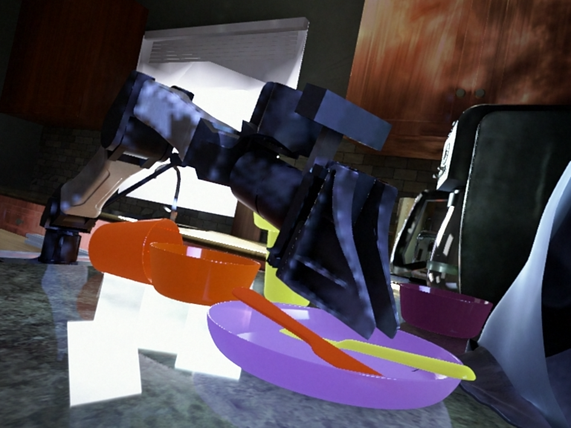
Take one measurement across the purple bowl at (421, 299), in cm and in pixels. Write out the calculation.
Physical span: about 10.4 cm
Edge pixels: (400, 302), (484, 321)
Apparent span = sqrt((484 - 400)^2 + (321 - 302)^2) = 86 px
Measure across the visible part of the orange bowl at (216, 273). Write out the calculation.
Physical span: about 10.2 cm
Edge pixels: (150, 267), (250, 286)
Apparent span = sqrt((250 - 150)^2 + (286 - 267)^2) = 102 px
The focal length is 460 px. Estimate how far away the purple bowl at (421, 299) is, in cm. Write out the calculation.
Distance = focal length * physical span / apparent span = 460 * 10.4 / 86 = 55.6 cm
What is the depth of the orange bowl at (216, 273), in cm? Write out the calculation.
Distance = focal length * physical span / apparent span = 460 * 10.2 / 102 = 46.0 cm
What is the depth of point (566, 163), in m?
0.682
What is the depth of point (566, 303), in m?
0.417
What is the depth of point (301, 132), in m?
0.411
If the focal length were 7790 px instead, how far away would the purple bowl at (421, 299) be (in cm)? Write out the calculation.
Distance = focal length * physical span / apparent span = 7790 * 10.4 / 86 = 942.0 cm
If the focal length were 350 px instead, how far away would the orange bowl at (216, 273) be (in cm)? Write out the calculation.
Distance = focal length * physical span / apparent span = 350 * 10.2 / 102 = 35.0 cm
